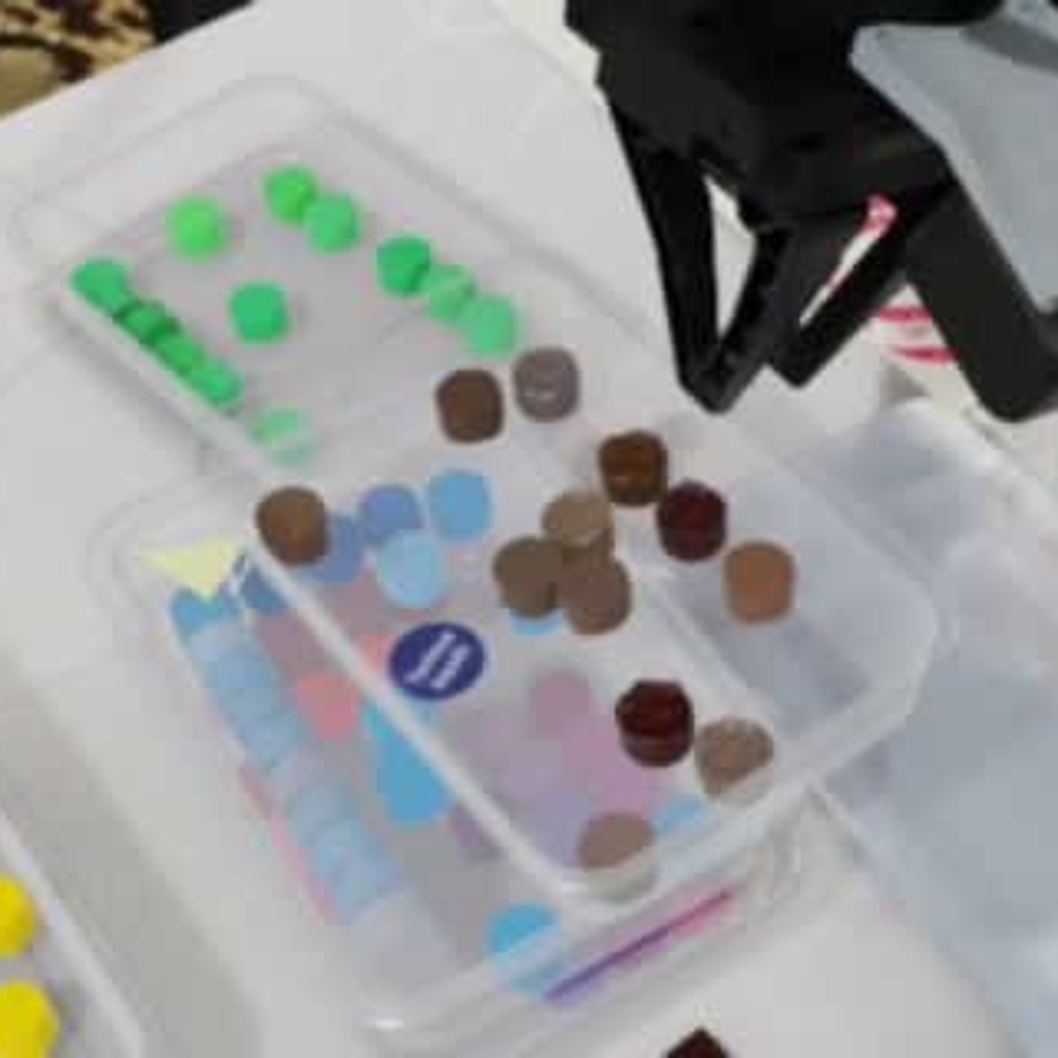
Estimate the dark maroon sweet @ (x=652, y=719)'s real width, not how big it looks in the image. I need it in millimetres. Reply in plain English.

The estimated width of the dark maroon sweet @ (x=652, y=719) is 17mm.

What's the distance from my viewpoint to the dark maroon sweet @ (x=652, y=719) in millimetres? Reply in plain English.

The distance between the camera and the dark maroon sweet @ (x=652, y=719) comes out to 465mm.

